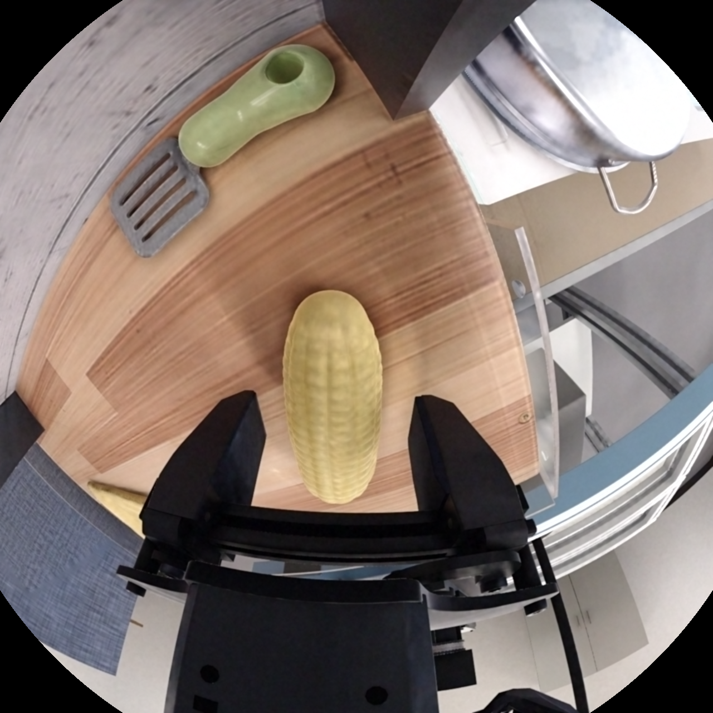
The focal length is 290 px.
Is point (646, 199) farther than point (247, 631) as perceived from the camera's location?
Yes

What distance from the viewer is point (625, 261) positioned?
56.5 cm

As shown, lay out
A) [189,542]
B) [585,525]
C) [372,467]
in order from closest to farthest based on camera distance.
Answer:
[189,542], [372,467], [585,525]

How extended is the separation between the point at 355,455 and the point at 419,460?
2.3 cm

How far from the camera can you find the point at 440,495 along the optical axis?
59 millimetres

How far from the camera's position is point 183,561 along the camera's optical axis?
50 millimetres

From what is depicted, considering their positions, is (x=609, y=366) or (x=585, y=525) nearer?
(x=585, y=525)

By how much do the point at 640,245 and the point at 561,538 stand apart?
1.317 feet

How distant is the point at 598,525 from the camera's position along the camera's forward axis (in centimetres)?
28.5

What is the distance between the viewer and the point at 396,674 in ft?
0.050

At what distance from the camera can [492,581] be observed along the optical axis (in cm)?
4.6

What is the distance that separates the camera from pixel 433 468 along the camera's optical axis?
64 millimetres

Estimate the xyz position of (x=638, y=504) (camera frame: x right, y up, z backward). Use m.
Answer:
(0.423, -0.223, -0.252)

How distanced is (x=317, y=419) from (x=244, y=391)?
2.8cm

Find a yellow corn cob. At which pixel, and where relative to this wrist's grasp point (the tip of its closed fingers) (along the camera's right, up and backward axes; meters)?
(315, 353), offset (-0.004, 0.023, 0.020)

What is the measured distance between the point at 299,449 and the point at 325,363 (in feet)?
0.122

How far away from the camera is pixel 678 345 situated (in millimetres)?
701

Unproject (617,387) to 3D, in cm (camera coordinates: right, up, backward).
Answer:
(98.4, -11.7, -79.5)
